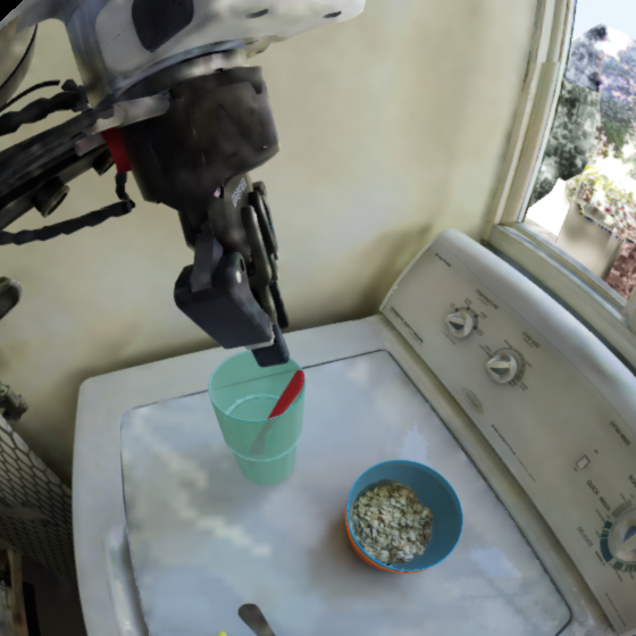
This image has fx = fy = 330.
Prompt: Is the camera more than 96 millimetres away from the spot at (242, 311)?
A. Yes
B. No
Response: A.

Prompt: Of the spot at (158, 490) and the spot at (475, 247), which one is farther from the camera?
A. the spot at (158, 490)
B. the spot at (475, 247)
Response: B.

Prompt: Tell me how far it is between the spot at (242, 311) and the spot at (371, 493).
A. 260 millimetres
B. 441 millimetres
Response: A.

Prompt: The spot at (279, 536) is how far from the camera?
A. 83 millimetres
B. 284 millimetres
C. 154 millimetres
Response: B.

